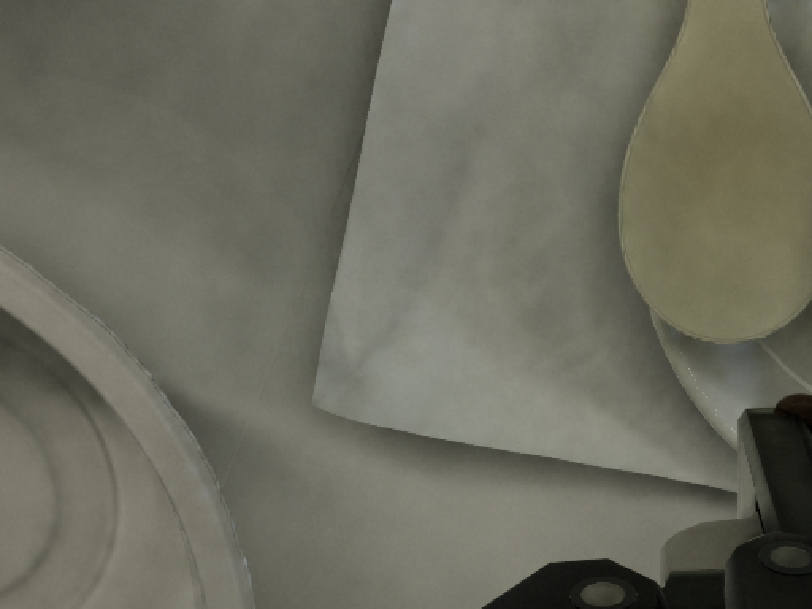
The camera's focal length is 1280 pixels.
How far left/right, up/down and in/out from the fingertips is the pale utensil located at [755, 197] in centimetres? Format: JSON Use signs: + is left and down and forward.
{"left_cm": 0, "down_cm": -2, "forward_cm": 6}
